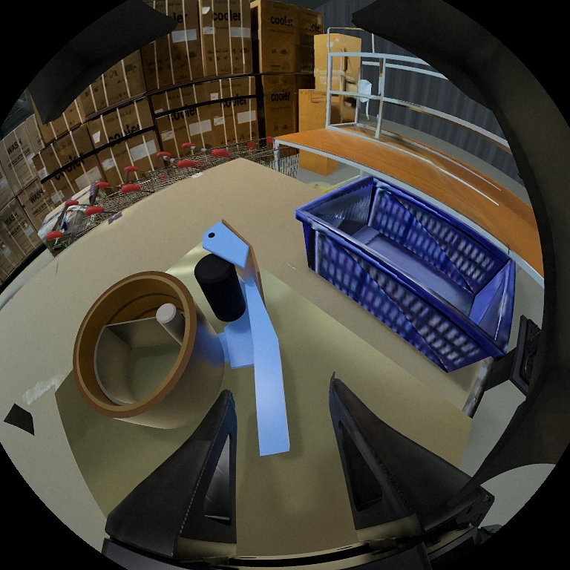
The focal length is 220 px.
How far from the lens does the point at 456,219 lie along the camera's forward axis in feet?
1.272

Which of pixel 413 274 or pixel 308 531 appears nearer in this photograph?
pixel 308 531

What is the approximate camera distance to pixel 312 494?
3.28 inches

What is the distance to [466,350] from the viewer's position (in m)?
0.261

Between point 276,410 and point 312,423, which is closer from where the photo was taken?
point 276,410

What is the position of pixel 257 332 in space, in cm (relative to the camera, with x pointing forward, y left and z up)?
(10.8, 1.4, -2.3)

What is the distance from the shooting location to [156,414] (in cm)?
7.8

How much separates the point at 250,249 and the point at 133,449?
151mm

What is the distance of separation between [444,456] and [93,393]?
206mm

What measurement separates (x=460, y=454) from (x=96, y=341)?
248 millimetres

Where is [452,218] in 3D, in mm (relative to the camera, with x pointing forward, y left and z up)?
(394, -379, 150)

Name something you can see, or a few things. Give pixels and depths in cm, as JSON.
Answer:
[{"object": "light blue holder", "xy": [257, 341], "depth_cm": 10.5}, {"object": "brown tape roll", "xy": [115, 304], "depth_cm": 11.9}, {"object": "blue plastic crate", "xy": [472, 277], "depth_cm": 41.5}]

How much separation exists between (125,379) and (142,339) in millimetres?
34

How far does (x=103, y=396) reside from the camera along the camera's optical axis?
84 millimetres

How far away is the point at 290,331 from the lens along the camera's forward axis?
150 millimetres

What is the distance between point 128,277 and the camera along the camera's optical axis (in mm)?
119

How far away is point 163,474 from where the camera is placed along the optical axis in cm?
3.8

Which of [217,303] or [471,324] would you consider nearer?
[217,303]
